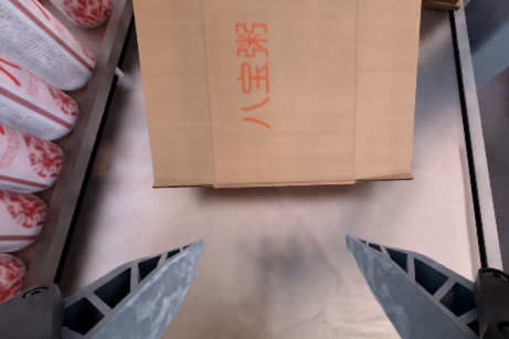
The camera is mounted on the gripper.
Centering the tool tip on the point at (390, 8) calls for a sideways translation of eleven centimetres right.
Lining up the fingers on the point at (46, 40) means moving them twenty-four centimetres left and seventeen centimetres up.
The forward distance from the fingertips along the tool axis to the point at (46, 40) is fourteen centimetres.
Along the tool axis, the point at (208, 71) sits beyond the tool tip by ten centimetres.
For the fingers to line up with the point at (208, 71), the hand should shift six centimetres left.
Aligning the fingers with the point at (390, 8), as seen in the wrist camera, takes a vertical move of eighteen centimetres up.
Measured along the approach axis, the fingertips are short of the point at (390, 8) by eleven centimetres.
